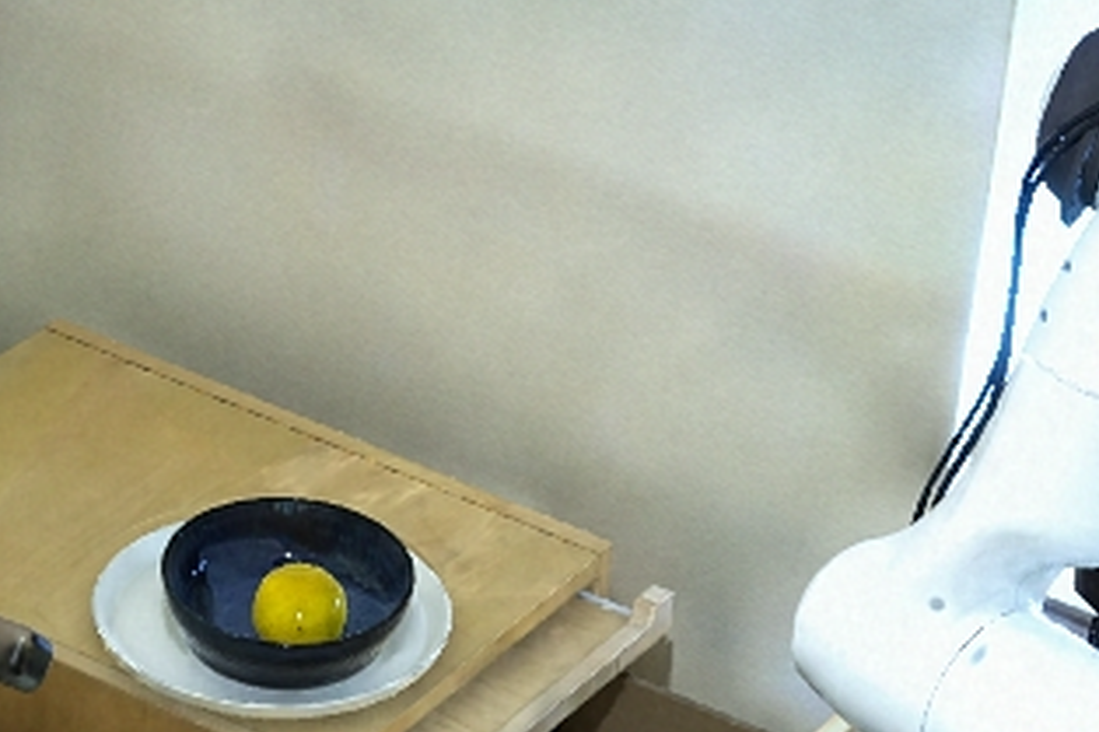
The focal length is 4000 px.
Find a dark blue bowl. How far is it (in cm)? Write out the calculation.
Pixel: (351, 548)
Edges: (165, 593), (412, 593)
Apparent span = 412 - 165 = 247 px
Real span ≈ 17.9 cm
Distance = focal length * real span / apparent span = 4000 * 17.9 / 247 = 289.9 cm
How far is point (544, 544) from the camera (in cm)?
309.5
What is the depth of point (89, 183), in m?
3.38
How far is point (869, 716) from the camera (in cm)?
222.7
